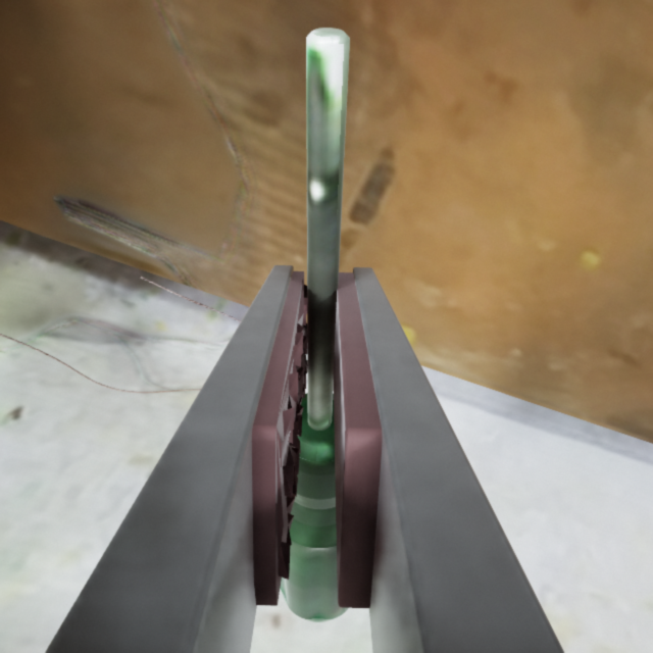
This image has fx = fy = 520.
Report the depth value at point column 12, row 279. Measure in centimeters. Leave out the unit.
31.5
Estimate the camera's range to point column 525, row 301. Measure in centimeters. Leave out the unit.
25.2
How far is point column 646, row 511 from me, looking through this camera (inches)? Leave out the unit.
16.1
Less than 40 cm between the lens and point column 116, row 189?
yes
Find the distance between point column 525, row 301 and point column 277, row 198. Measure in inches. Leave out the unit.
5.0
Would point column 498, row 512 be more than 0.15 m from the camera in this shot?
yes
